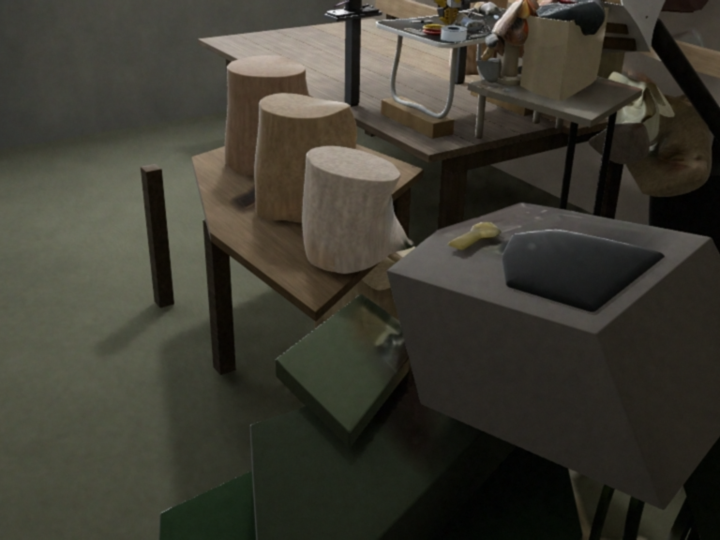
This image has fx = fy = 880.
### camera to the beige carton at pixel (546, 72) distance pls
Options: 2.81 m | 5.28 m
2.81 m

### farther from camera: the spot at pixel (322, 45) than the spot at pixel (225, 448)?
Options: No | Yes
Yes

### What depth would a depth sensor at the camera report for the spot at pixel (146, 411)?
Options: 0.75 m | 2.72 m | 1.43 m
2.72 m

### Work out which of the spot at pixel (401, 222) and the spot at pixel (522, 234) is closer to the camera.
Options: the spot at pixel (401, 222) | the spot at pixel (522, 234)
the spot at pixel (522, 234)

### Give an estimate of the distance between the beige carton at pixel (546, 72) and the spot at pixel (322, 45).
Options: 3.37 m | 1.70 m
1.70 m

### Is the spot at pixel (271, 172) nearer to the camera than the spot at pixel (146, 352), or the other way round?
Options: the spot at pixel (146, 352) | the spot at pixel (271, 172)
the spot at pixel (271, 172)

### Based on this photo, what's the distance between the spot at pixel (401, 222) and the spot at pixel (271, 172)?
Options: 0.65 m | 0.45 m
0.65 m

